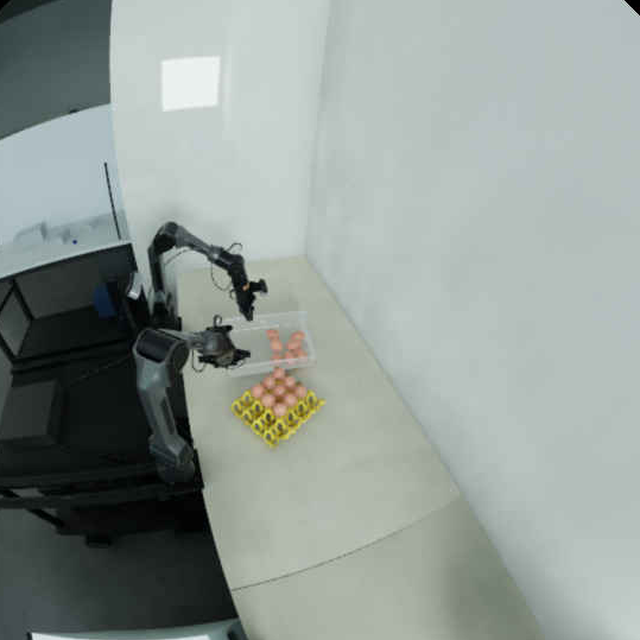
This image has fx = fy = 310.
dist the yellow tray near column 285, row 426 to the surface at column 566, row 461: 741 millimeters
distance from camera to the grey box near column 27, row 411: 696 millimeters
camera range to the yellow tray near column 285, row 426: 870 millimeters
